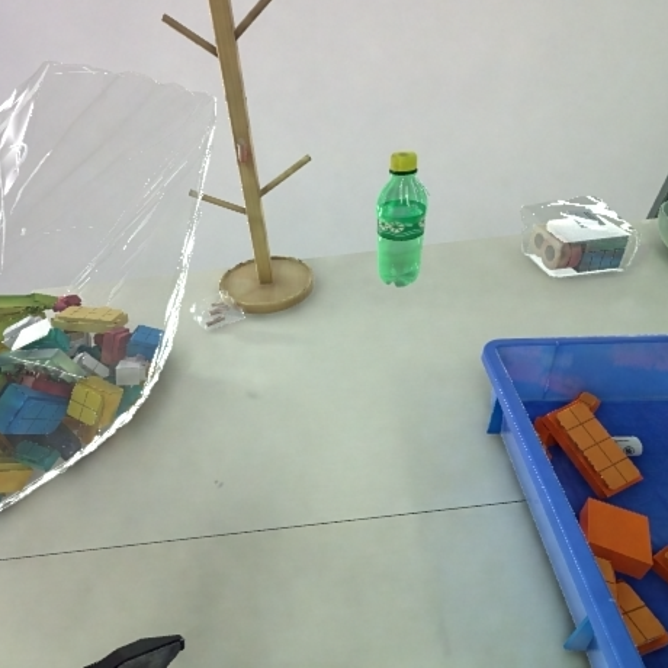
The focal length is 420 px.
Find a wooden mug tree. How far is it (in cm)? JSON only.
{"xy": [256, 279], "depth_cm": 58.9}
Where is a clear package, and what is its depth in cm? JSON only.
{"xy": [593, 237], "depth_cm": 51.2}
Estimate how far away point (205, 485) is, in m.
0.35
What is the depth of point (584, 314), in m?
0.48
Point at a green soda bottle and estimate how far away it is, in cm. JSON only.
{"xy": [392, 234], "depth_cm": 51.0}
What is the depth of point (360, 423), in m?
0.38
